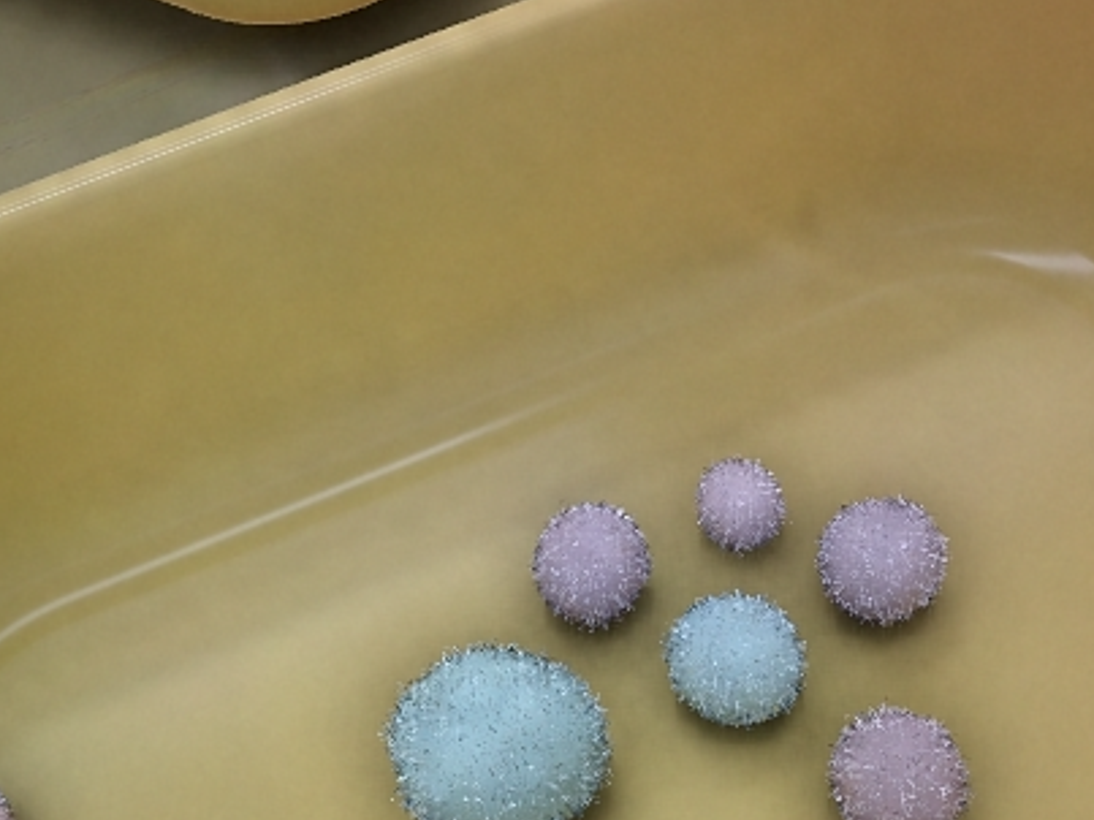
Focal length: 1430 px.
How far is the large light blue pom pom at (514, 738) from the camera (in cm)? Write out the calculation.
Real size ≈ 2.9 cm
Edge pixels: (396, 771), (602, 715)
Size in pixels = sqrt((602 - 396)^2 + (771 - 715)^2) = 213 px
Depth = focal length * real size / size in pixels = 1430 * 2.9 / 213 = 19.5 cm
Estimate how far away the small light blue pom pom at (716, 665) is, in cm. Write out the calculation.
Real size ≈ 1.9 cm
Edge pixels: (670, 682), (800, 635)
Size in pixels = sqrt((800 - 670)^2 + (682 - 635)^2) = 138 px
Depth = focal length * real size / size in pixels = 1430 * 1.9 / 138 = 19.7 cm
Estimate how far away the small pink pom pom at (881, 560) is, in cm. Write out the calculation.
Real size ≈ 1.7 cm
Edge pixels: (841, 509), (917, 606)
Size in pixels = sqrt((917 - 841)^2 + (606 - 509)^2) = 123 px
Depth = focal length * real size / size in pixels = 1430 * 1.7 / 123 = 19.8 cm
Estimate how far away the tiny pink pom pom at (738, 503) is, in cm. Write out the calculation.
Real size ≈ 1.4 cm
Edge pixels: (730, 456), (745, 545)
Size in pixels = sqrt((745 - 730)^2 + (545 - 456)^2) = 90 px
Depth = focal length * real size / size in pixels = 1430 * 1.4 / 90 = 22.2 cm
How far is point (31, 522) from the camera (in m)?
0.223
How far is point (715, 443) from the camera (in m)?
0.228
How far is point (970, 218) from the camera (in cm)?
24.1
